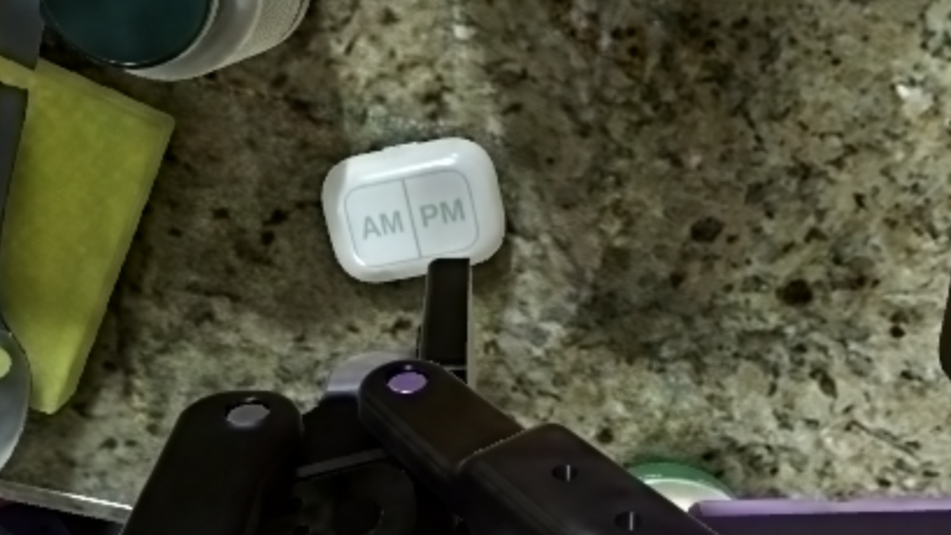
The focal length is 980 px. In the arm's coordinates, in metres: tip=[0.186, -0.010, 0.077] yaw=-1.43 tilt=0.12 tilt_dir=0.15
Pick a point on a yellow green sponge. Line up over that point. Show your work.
Yellow green sponge: at (47, 287)
Where the gripper would land: (595, 126)
Offset right in the image ≈ -0.190 m
Offset up in the image ≈ -0.049 m
Image right, in the arm's axes = (cos(yaw), sin(yaw)) = (cos(-1.43), sin(-1.43)) = (0.140, -0.990)
Image up, in the arm's axes = (-sin(yaw), cos(yaw)) = (0.990, 0.140)
Move = offset right · image right + offset up · image up = -0.190 · (0.140, -0.990) + (-0.049) · (0.990, 0.140) = (-0.075, 0.181) m
Target = tip + move = (0.186, -0.010) + (-0.075, 0.181) = (0.111, 0.171) m
Length of the move = √((-0.075)² + 0.181²) = 0.196 m
Lined up to begin with (within 0.02 m)? 0.196 ≥ 0.02, so no
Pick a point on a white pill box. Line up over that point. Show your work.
White pill box: at (415, 184)
Where the gripper would land: (595, 126)
Offset right in the image ≈ -0.062 m
Offset up in the image ≈ -0.014 m
Image right, in the arm's axes = (cos(yaw), sin(yaw)) = (cos(-1.43), sin(-1.43)) = (0.140, -0.990)
Image up, in the arm's axes = (-sin(yaw), cos(yaw)) = (0.990, 0.140)
Move = offset right · image right + offset up · image up = -0.062 · (0.140, -0.990) + (-0.014) · (0.990, 0.140) = (-0.023, 0.059) m
Target = tip + move = (0.186, -0.010) + (-0.023, 0.059) = (0.163, 0.049) m
Length of the move = √((-0.023)² + 0.059²) = 0.063 m
Lined up to begin with (within 0.02 m)? 0.063 ≥ 0.02, so no
